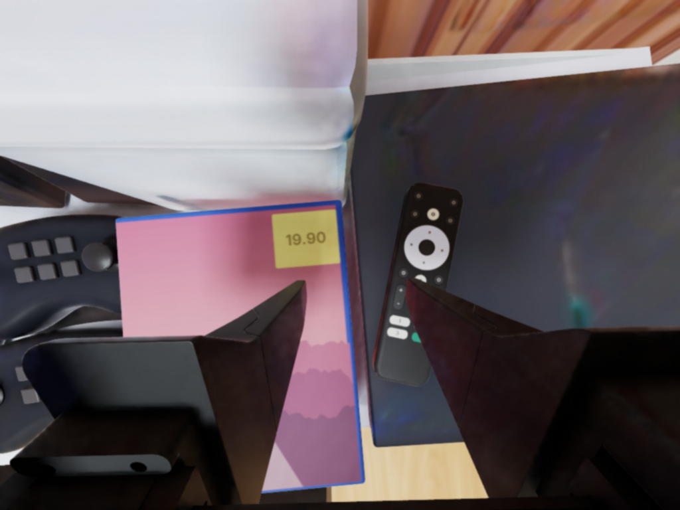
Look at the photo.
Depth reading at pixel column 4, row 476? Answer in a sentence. The distance between the lens and pixel column 4, row 476 is 39.0 centimetres.
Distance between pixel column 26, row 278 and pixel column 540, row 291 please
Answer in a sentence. Pixel column 540, row 291 lies at a distance from pixel column 26, row 278 of about 36.6 centimetres.
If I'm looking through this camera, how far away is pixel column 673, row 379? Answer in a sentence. Pixel column 673, row 379 is at a depth of 3.9 centimetres.
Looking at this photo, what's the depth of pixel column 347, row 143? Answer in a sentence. Measured from the camera, pixel column 347, row 143 is 9.3 centimetres away.
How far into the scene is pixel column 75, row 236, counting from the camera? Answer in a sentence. In camera coordinates, pixel column 75, row 236 has a depth of 17.0 centimetres.
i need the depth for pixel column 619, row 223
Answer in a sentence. In this image, the depth of pixel column 619, row 223 is roughly 16.3 centimetres.
